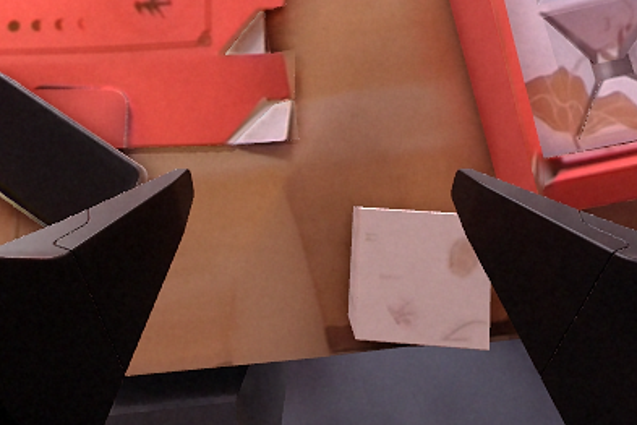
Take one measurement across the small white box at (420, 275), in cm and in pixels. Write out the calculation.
Physical size ~ 8.3 cm
Edge pixels: (417, 343), (424, 210)
Size in the image = sqrt((424 - 417)**2 + (343 - 210)**2) = 133 px
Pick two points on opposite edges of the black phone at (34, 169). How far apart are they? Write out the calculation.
Physical size ~ 8.0 cm
Edge pixels: (11, 204), (69, 118)
Size in the image = sqrt((69 - 11)**2 + (204 - 118)**2) = 104 px
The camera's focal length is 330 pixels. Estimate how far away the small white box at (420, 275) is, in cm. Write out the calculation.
Distance = focal length * physical size / size in the image = 330 * 8.3 / 133 = 20.6 cm
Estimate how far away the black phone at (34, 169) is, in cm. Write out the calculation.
Distance = focal length * physical size / size in the image = 330 * 8.0 / 104 = 25.4 cm
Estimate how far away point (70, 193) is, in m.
0.255
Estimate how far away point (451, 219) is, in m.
0.211
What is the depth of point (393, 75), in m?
0.265
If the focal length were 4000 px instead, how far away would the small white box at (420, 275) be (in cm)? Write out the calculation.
Distance = focal length * physical size / size in the image = 4000 * 8.3 / 133 = 249.6 cm
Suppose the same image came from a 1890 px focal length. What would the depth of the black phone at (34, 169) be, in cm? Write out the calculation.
Distance = focal length * physical size / size in the image = 1890 * 8.0 / 104 = 145.4 cm
